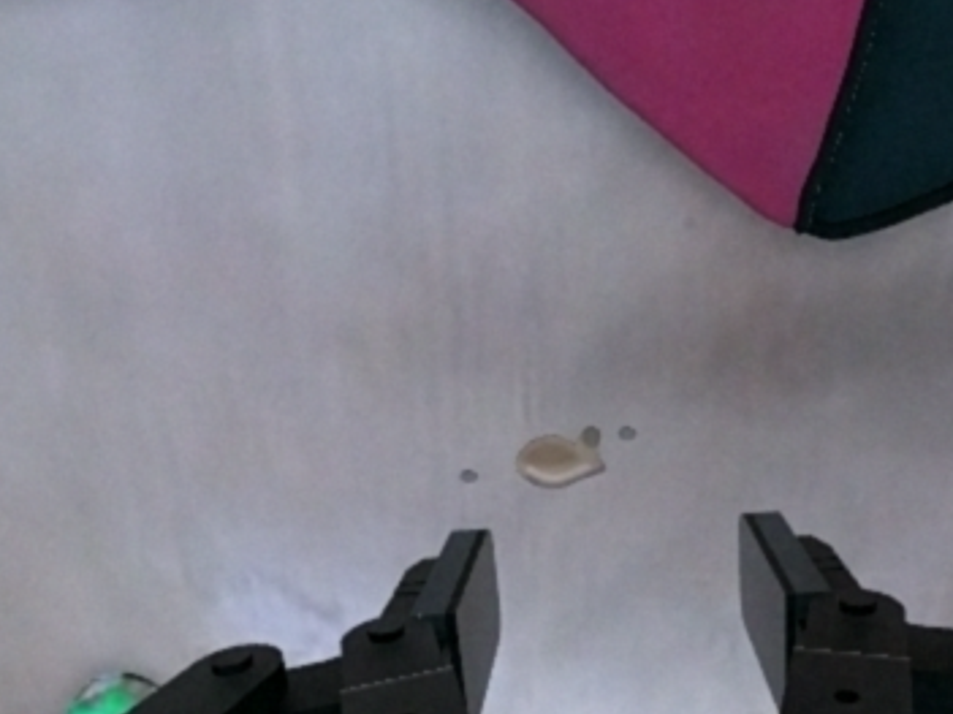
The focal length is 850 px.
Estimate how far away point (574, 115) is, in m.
0.233
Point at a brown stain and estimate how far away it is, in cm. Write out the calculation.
Position in the image: (560, 465)
Endpoints: (516, 469), (597, 453)
Span in the image = sqrt((597 - 516)^2 + (469 - 453)^2) = 83 px
Real span: about 2.8 cm
Distance = focal length * real span / span in the image = 850 * 2.8 / 83 = 28.7 cm
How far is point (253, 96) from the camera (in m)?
0.230
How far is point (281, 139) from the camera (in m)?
0.235
